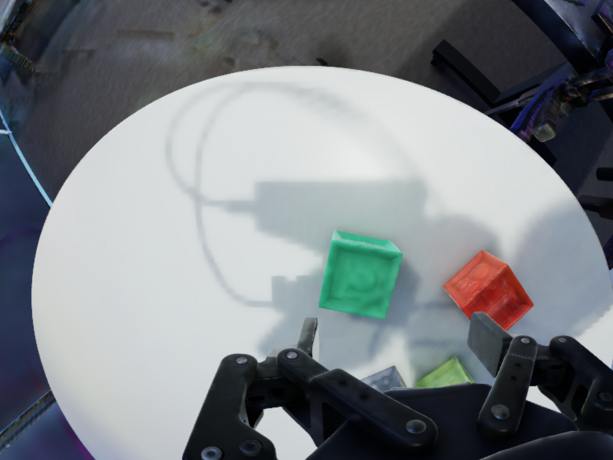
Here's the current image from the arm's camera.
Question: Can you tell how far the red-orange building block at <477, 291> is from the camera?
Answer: 8.2 inches

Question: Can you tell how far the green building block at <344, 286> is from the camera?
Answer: 8.8 inches

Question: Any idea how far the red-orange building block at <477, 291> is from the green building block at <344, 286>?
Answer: 4.2 inches

